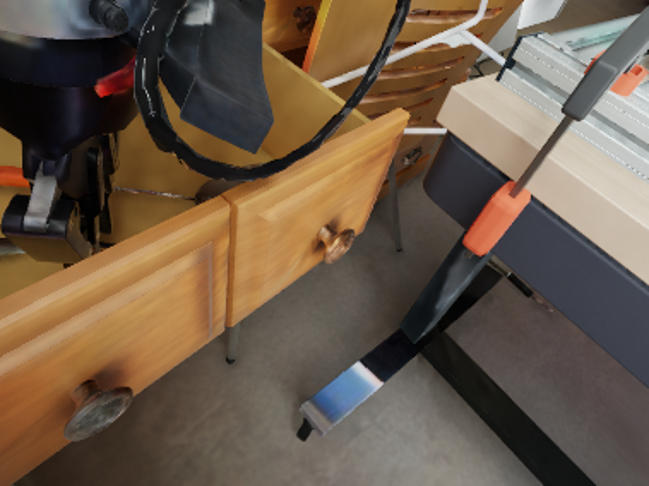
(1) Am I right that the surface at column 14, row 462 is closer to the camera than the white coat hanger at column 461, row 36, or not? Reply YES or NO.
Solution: YES
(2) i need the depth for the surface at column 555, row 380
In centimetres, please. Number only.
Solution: 100.5
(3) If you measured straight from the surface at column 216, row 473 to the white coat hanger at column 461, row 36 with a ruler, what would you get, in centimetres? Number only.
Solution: 78.2
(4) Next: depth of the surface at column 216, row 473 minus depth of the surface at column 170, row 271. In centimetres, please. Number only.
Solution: 53.3
